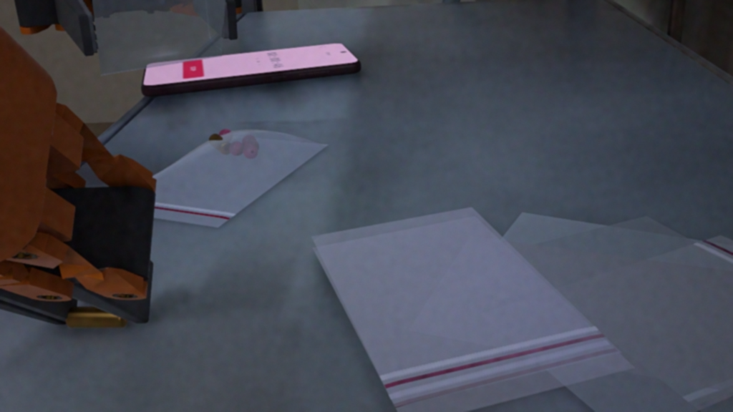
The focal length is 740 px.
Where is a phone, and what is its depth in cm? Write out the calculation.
Location: (326, 56)
Opposite edges: (141, 81), (355, 57)
Size in pixels = sqrt((355 - 141)**2 + (81 - 57)**2) = 215 px
Real size ~ 15.6 cm
Depth = focal length * real size / size in pixels = 740 * 15.6 / 215 = 53.7 cm
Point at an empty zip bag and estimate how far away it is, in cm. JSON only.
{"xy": [459, 280], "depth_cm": 25.4}
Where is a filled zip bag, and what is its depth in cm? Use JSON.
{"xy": [248, 160], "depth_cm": 37.4}
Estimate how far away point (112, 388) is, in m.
0.22
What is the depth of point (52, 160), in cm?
14.9
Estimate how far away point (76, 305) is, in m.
0.26
